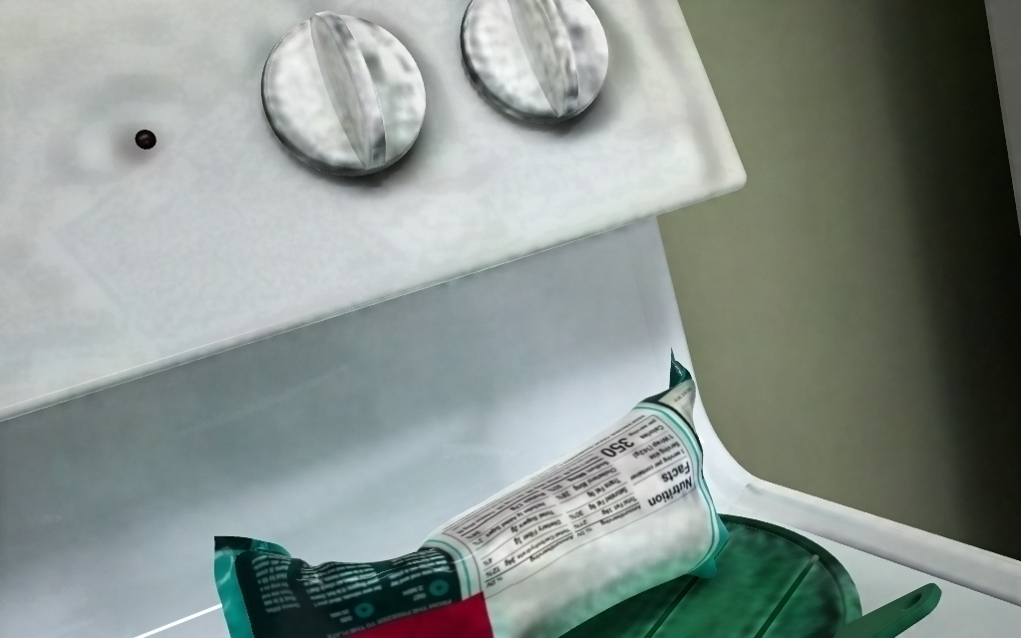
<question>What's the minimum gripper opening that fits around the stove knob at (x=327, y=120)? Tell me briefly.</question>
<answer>Probably around 2.1 inches.</answer>
